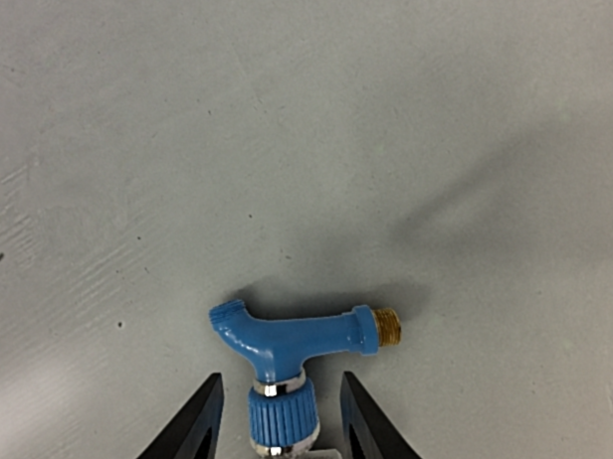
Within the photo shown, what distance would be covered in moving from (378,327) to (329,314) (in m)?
0.033

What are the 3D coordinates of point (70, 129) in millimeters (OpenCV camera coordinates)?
(-140, -58, 156)

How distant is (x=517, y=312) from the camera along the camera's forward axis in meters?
0.166

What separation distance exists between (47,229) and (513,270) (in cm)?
29.3

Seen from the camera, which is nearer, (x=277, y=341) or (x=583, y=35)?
(x=277, y=341)

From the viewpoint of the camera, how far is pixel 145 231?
0.510ft

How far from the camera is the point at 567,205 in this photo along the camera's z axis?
170 millimetres

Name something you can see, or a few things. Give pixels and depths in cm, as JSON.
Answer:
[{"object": "blue water faucet", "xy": [264, 347], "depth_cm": 12.9}]

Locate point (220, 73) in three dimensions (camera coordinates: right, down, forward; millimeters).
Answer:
(-52, -92, 161)

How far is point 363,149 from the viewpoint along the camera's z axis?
0.539 ft

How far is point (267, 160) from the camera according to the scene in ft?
0.528

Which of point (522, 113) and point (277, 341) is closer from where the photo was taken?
point (277, 341)

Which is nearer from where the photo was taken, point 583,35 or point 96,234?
point 96,234

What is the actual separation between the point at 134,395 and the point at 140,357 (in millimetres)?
25

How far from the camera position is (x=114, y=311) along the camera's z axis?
0.153m

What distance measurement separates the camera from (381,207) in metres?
0.164

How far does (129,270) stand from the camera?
15.4 centimetres

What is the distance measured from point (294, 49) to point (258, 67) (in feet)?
0.080
